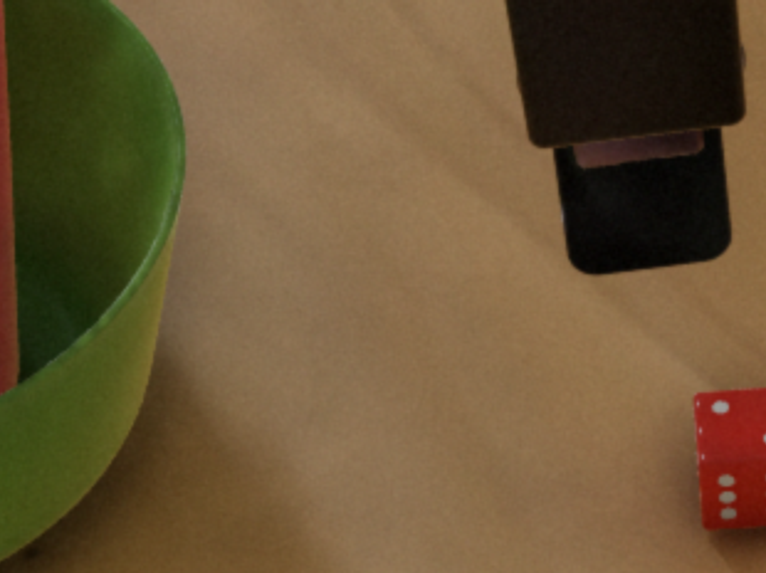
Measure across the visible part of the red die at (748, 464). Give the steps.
Actual size ≈ 2.1 cm
Opposite edges: (743, 389), (753, 525)
Size in pixels = √((753 − 743)² + (525 − 389)²) = 136 px
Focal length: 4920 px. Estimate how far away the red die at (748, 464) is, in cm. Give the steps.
Depth = focal length × actual size / size in pixels = 4920 × 2.1 / 136 = 76.0 cm
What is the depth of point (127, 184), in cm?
76.2
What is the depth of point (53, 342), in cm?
77.0
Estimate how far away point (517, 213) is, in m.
0.789
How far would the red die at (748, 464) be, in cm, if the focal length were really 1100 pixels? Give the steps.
Depth = focal length × actual size / size in pixels = 1100 × 2.1 / 136 = 17.0 cm
